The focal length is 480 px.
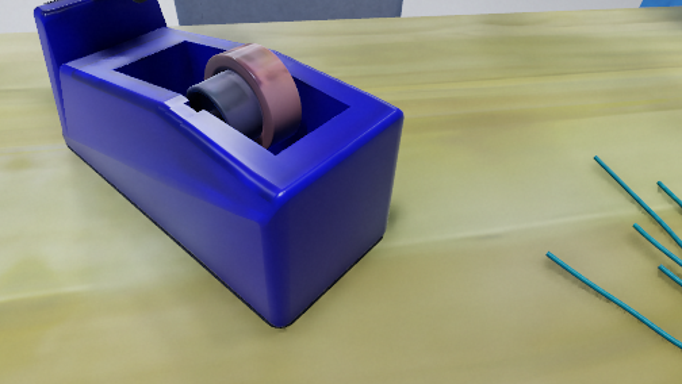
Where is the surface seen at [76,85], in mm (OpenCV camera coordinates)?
(-100, -40, 187)

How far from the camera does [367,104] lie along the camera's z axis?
150 mm

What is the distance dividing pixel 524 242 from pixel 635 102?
141 mm

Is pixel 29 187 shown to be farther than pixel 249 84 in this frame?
Yes

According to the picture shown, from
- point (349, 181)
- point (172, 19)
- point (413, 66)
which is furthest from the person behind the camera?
point (172, 19)

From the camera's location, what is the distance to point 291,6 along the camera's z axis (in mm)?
385

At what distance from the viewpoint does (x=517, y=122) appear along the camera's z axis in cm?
25.5

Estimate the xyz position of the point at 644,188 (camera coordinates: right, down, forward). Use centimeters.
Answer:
(14.4, -0.2, 22.2)

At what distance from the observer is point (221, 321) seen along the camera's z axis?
170mm

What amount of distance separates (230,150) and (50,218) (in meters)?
0.111

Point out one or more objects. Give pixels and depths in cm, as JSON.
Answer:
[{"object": "blue tape dispenser", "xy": [118, 116], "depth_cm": 17.0}]

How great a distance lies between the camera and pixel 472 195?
0.216 meters

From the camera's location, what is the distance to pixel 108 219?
7.89 inches

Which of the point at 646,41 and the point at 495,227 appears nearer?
the point at 495,227

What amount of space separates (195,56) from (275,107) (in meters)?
0.067

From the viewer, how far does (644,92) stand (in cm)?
27.9

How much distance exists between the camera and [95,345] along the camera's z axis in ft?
0.536

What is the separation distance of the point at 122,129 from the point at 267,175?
0.241ft
